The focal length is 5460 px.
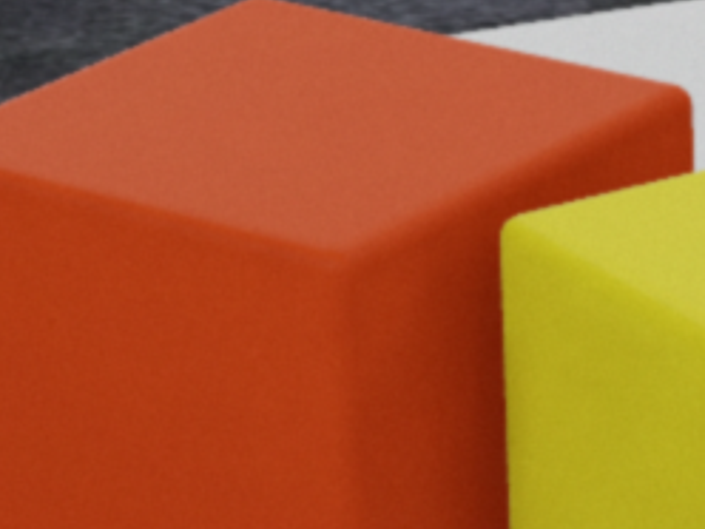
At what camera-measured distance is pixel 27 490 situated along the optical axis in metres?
0.464

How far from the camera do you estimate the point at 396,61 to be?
0.476 meters

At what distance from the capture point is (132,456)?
0.454 meters

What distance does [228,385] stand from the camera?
444mm

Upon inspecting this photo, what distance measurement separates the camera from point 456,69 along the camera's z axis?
0.474m

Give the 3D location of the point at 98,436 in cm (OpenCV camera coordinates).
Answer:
(-2.1, 1.4, 45.6)

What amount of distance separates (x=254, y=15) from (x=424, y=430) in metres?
0.059

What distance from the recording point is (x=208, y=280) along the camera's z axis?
44.2cm

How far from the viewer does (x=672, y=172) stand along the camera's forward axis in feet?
1.533

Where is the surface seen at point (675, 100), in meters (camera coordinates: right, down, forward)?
(0.028, -0.014, 0.466)

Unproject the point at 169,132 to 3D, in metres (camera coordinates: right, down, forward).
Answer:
(-0.015, -0.011, 0.462)

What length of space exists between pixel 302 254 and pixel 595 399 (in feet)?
0.086

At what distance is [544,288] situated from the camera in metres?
0.435

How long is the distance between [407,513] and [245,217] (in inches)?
1.10

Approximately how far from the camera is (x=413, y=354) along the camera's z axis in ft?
1.452
